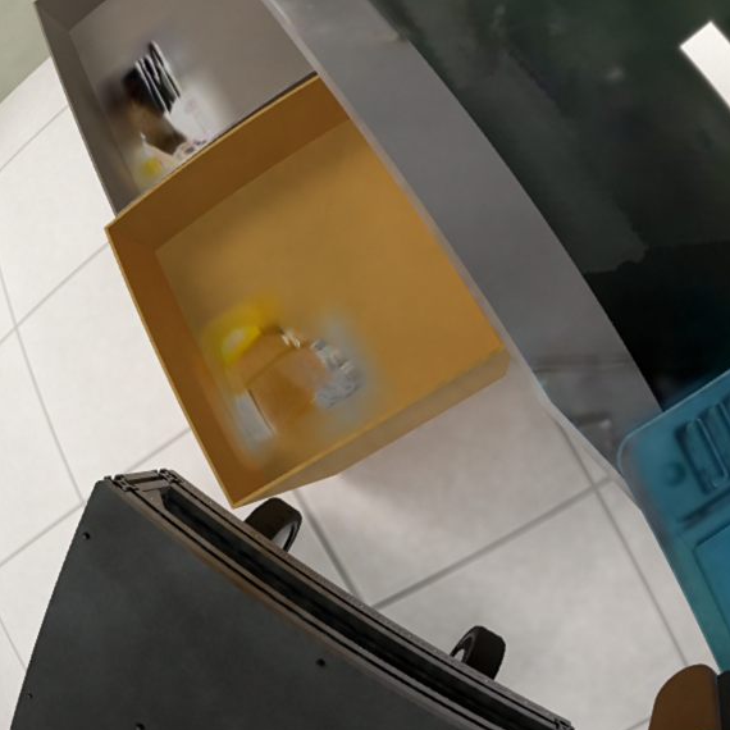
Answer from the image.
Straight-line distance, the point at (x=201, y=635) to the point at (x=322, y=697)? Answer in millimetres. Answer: Straight line: 121 millimetres.
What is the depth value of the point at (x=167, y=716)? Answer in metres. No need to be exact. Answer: The depth is 0.46 metres.
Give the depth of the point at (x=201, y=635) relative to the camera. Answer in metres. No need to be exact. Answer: Somewhere near 0.46 metres.
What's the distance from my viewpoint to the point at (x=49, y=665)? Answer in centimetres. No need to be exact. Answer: Depth: 50 centimetres.
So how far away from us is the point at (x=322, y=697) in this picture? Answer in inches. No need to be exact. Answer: It's roughly 17 inches from the lens.
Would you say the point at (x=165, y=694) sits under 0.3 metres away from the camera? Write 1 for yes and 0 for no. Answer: 0
